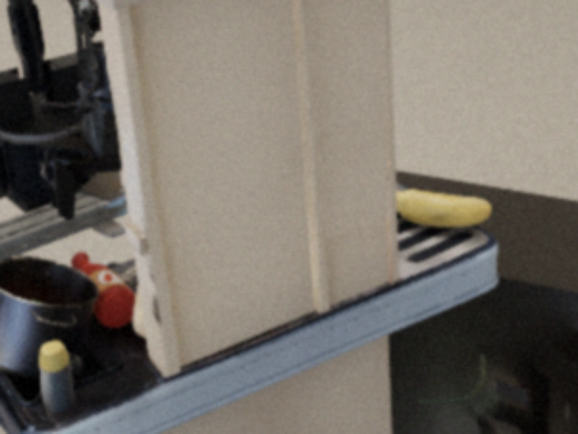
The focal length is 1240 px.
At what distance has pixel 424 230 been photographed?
1152 mm

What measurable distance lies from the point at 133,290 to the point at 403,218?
0.27 m

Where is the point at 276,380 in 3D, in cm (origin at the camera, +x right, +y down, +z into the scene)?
(-1.1, 13.6, 104.0)

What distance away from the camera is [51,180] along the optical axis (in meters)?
0.98

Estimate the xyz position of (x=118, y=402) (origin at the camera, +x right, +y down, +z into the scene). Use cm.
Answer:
(-13.2, 14.3, 96.1)

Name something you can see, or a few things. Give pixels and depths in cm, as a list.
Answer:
- red ketchup bottle (106,303): 102.4 cm
- silver metal pot (20,344): 98.6 cm
- yellow banana (436,207): 113.6 cm

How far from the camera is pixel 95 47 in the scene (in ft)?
3.14

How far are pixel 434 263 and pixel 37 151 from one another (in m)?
0.40

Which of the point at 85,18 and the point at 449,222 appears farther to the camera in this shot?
the point at 449,222

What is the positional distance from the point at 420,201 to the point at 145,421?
33.4cm

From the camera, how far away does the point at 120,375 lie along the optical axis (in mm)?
990

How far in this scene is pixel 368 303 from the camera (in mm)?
1064

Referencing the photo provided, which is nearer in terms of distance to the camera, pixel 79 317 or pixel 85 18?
pixel 85 18

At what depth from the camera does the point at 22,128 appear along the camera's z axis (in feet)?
3.94

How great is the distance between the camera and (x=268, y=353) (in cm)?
102.3

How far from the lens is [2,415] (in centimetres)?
100.0

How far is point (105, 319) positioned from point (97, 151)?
5.98 inches

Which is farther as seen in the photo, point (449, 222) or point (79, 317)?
point (449, 222)
